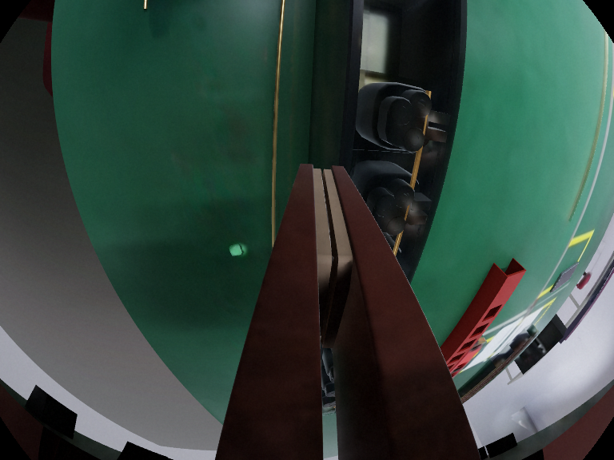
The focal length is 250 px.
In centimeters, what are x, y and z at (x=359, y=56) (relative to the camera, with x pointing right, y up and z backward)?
(1.9, 6.3, -7.4)

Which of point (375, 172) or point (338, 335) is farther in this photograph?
point (375, 172)

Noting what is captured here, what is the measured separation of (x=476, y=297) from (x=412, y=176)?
310mm

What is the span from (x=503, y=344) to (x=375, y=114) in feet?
2.802

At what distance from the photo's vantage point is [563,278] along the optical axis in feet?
1.397

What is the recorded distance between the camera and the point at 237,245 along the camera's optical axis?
0.176 metres

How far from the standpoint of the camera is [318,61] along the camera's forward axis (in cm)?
11.1

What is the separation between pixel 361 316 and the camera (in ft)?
0.082

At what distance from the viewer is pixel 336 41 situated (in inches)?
3.19

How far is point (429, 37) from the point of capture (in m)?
0.093

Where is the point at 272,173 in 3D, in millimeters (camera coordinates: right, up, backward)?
(-22, 36, -153)

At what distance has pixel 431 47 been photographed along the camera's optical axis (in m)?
0.094

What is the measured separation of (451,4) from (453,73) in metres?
0.041

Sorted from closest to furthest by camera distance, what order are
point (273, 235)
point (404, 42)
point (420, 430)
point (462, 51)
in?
1. point (420, 430)
2. point (462, 51)
3. point (404, 42)
4. point (273, 235)

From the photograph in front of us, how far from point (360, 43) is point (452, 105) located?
0.052 metres

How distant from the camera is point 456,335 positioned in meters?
0.334
